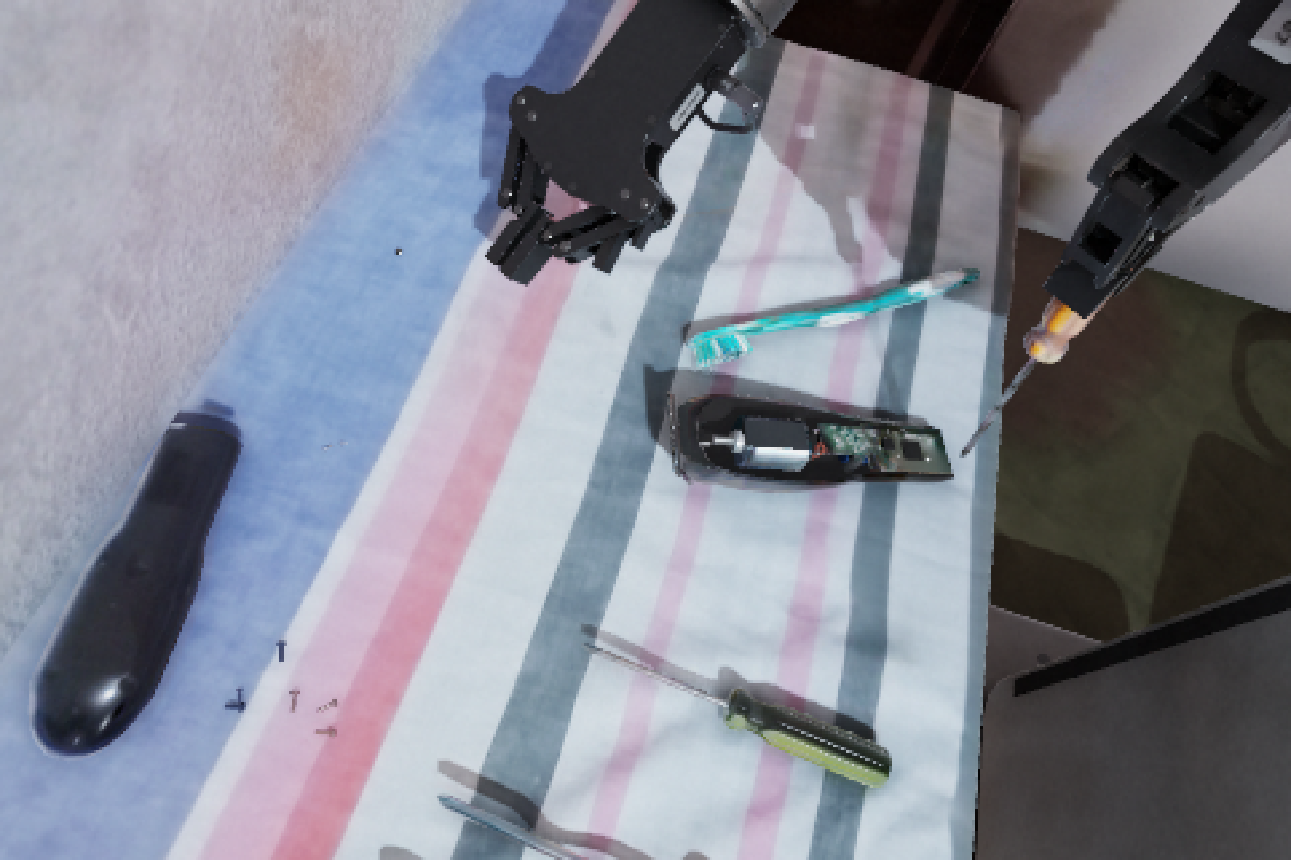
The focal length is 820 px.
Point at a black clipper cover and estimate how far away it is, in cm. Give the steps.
Position in the image: (121, 617)
Endpoints: (83, 568), (187, 617)
Apparent size = sqrt((187 - 83)^2 + (617 - 568)^2) = 115 px
Physical size: about 4.5 cm
Depth = focal length * physical size / apparent size = 820 * 4.5 / 115 = 32.1 cm
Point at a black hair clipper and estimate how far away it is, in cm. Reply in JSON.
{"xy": [831, 443], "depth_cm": 38.9}
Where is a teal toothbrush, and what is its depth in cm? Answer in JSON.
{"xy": [732, 344], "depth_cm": 42.0}
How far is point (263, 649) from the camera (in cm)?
33.1
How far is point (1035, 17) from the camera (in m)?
1.178
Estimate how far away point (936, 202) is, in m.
0.510
